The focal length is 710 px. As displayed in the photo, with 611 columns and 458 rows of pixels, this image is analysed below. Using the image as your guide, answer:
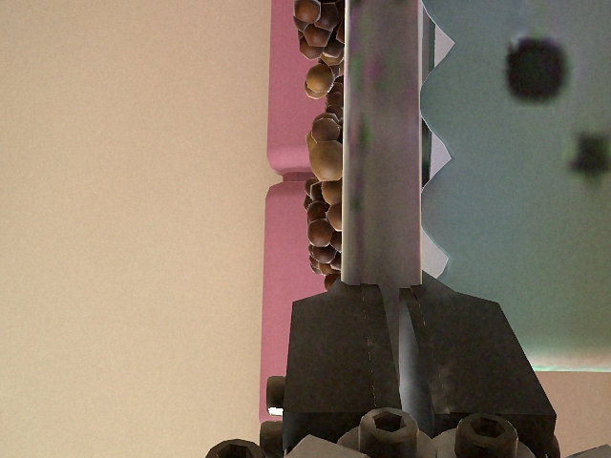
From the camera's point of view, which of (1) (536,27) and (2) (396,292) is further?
(1) (536,27)

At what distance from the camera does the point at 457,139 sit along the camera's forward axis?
5.78 inches

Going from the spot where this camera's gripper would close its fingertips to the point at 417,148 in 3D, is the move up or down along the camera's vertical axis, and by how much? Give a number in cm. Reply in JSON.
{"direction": "up", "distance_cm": 1.9}

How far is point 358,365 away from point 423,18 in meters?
0.157

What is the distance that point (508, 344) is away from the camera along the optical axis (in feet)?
0.279

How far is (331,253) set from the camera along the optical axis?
182 millimetres

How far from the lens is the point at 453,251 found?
5.83 inches

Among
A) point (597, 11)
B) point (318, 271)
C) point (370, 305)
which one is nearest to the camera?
point (370, 305)

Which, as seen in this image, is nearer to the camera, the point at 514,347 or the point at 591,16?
the point at 514,347

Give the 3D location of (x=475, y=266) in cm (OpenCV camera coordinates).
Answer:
(3.6, 0.8, 14.8)

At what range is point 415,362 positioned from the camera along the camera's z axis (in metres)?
0.086

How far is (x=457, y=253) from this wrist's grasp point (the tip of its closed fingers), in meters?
0.023

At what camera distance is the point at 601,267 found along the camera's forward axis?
0.483ft

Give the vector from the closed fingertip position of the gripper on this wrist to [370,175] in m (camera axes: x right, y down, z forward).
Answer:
(-0.003, -0.015, -0.026)

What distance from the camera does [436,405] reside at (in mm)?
74

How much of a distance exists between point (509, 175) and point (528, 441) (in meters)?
0.083

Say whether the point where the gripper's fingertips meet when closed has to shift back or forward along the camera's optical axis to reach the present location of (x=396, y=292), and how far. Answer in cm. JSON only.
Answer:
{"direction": "back", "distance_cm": 3.0}

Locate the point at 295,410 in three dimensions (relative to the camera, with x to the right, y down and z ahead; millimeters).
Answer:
(-1, 19, 73)

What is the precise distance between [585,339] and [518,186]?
0.115 ft

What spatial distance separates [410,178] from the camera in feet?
0.355

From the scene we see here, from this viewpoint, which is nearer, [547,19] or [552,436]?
[552,436]

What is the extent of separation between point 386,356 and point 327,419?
0.013 metres

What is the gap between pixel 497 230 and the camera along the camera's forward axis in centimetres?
14.8

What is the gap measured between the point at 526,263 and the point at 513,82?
38mm

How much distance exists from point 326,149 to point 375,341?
0.229 feet

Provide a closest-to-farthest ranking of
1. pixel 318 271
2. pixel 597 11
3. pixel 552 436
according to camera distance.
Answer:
pixel 552 436 < pixel 597 11 < pixel 318 271

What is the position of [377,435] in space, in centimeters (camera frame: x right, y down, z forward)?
(0.6, 1.8, 6.0)
